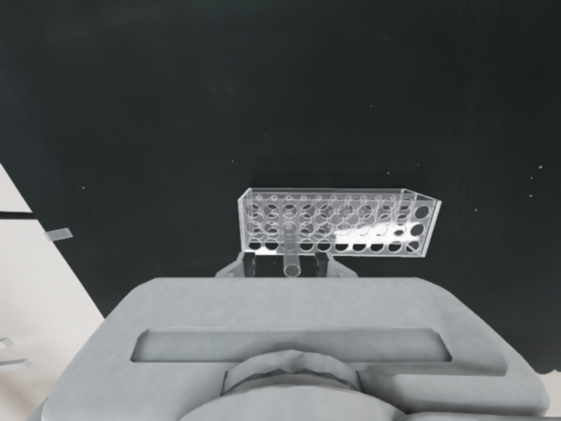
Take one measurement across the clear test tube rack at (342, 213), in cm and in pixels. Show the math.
True size ≈ 25.3 cm
Opposite edges: (239, 220), (435, 223)
Apparent size = sqrt((435 - 239)^2 + (223 - 220)^2) = 196 px
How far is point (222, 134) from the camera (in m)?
0.27
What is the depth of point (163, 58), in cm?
24.5
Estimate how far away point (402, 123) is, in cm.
26.3
